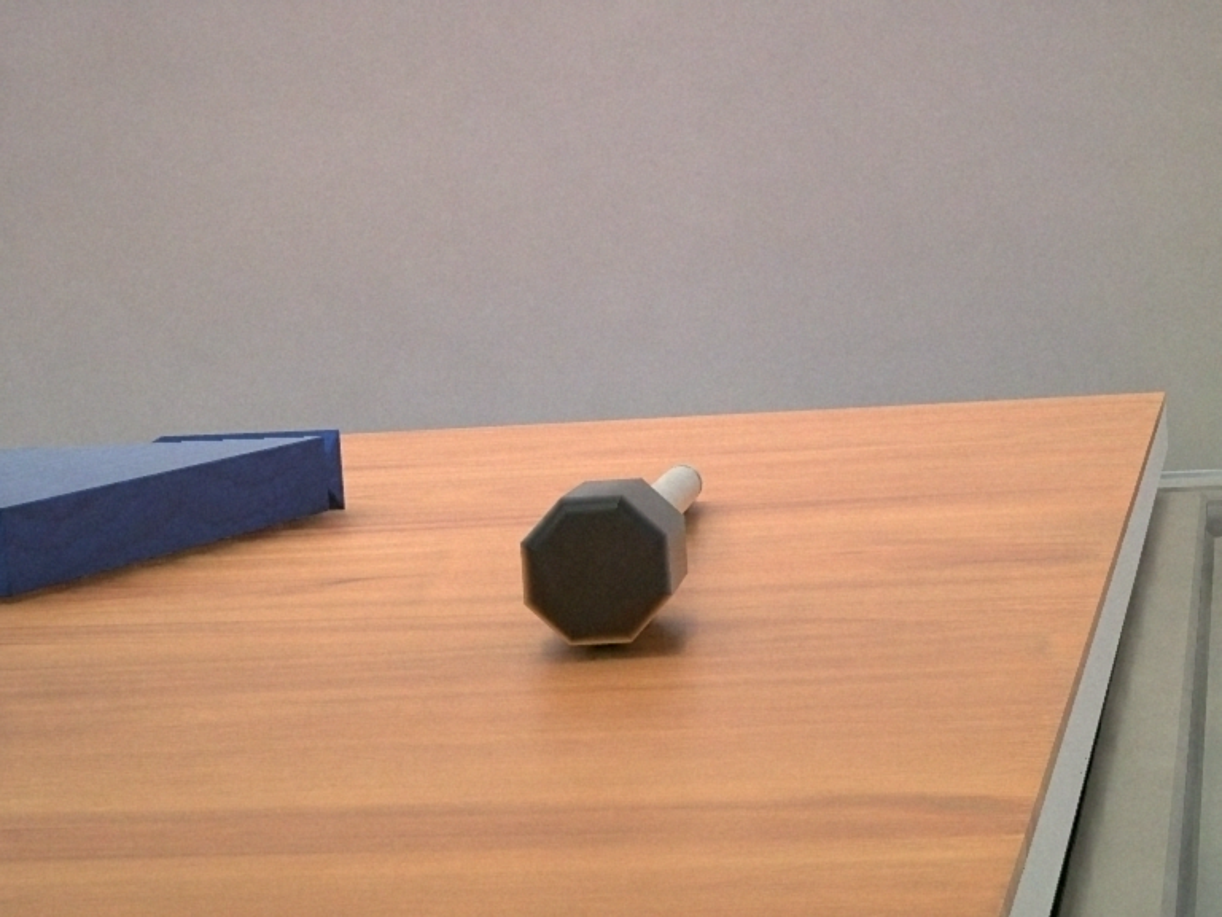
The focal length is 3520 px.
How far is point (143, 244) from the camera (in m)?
0.801
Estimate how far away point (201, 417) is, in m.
0.802
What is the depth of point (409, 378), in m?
0.793
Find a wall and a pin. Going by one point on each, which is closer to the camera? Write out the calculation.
Wall: at (272, 475), depth ≈ 54.4 cm
Pin: at (603, 535), depth ≈ 37.6 cm
Comparison: 37.6 < 54.4
Closer to the camera: pin
